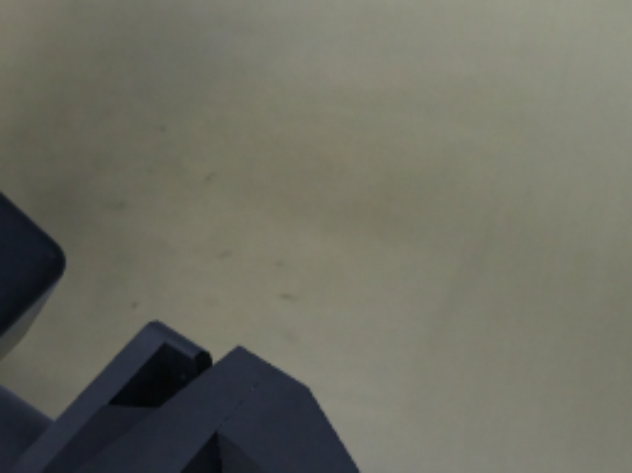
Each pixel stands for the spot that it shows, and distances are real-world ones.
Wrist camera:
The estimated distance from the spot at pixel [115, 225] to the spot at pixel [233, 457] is 19.9 cm.
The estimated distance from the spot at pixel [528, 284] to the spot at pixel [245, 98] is 12.3 cm.
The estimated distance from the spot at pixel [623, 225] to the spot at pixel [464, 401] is 8.5 cm.
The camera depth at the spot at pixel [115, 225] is 46.0 cm.
